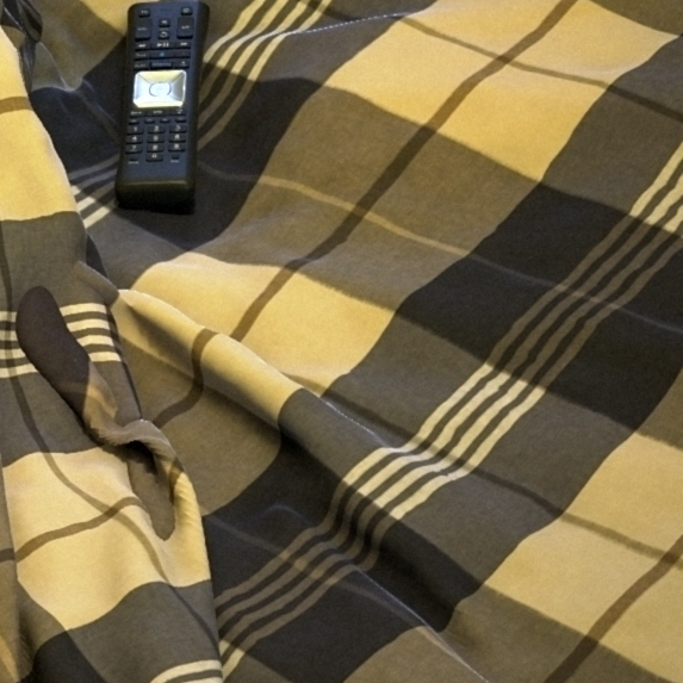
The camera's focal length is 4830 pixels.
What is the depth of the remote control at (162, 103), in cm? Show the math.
Actual size: about 4.7 cm
Edges: (124, 100), (199, 106)
Apparent size = sqrt((199 - 124)^2 + (106 - 100)^2) = 75 px
Distance = focal length * actual size / apparent size = 4830 * 4.7 / 75 = 302.7 cm
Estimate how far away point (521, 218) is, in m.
2.89
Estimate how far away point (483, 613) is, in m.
2.65
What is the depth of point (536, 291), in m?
2.83
